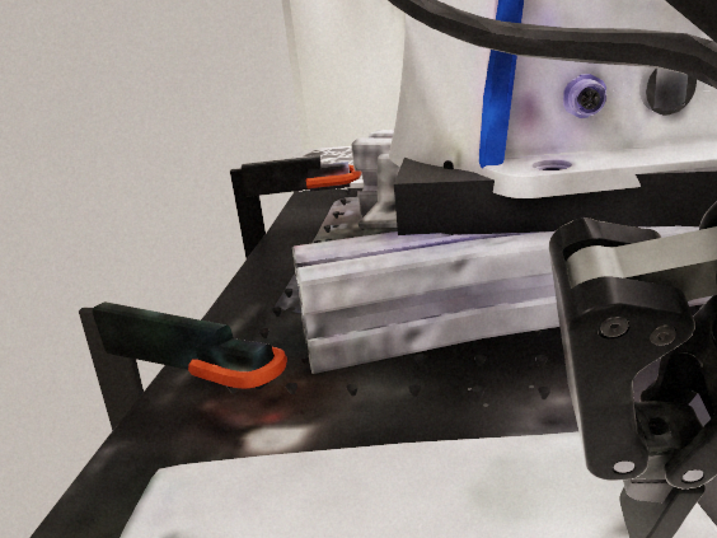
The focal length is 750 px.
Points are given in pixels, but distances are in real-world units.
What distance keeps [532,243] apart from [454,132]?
0.066 m

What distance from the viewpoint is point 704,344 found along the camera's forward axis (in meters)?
0.171

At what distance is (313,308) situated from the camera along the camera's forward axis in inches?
12.11

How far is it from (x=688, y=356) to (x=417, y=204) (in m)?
0.174

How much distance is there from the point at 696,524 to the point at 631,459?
81 mm

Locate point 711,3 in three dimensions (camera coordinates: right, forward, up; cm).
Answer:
(3.3, 7.0, 2.5)

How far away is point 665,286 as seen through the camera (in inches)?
5.51

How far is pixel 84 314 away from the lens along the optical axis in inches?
13.54

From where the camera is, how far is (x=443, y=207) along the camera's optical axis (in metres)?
0.334

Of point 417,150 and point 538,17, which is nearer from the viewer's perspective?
point 538,17

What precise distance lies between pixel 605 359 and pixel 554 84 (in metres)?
0.209

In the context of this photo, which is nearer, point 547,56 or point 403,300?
point 547,56

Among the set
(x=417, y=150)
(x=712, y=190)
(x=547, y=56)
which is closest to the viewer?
(x=547, y=56)

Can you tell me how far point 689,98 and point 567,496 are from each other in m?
0.188

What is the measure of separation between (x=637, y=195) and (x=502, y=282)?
6.9 centimetres

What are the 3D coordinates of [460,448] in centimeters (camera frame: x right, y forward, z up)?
(3.9, 27.7, -6.8)

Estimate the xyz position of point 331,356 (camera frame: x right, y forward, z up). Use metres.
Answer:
(-0.011, 0.317, -0.038)

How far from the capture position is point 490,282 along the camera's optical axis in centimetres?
33.2

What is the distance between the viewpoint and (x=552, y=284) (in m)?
0.335

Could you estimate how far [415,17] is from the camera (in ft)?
0.458

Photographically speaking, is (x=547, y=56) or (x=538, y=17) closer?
(x=547, y=56)

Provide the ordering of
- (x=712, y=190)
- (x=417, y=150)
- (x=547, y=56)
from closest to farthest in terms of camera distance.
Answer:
1. (x=547, y=56)
2. (x=712, y=190)
3. (x=417, y=150)

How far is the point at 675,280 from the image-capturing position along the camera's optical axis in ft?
0.462
